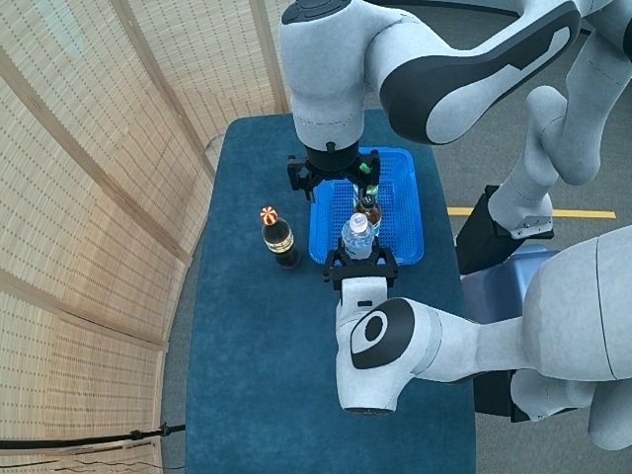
> camera to the surface at (69,313) distance pls
(in cm)
Its depth is about 88.5 centimetres.
> Can you tell me whether the cola bottle at (281,242) or the surface at (292,283) is closer to the camera?
I'd say the cola bottle at (281,242).
> how far the surface at (69,313) from the cola bottle at (281,242)
(in cm)
I'd say 88.1 centimetres.
